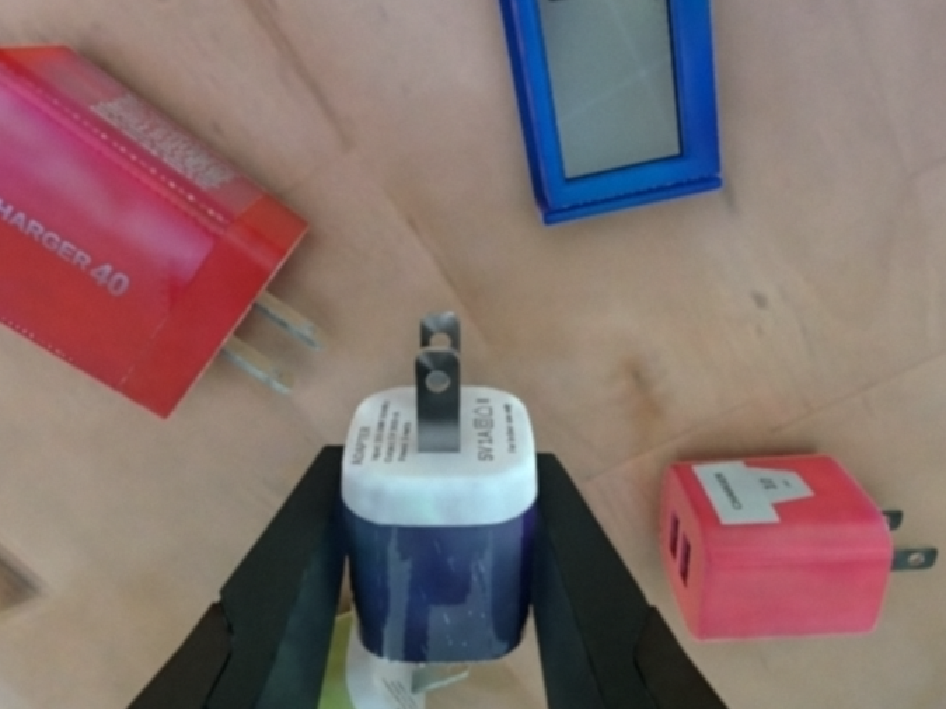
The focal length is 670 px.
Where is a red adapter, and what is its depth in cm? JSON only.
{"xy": [62, 161], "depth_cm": 10.9}
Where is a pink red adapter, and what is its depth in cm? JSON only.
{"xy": [753, 547], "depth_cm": 13.6}
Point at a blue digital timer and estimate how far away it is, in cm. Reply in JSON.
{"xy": [576, 13], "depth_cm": 11.3}
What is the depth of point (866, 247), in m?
0.14
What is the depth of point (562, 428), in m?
0.16
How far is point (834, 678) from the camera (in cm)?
19.8
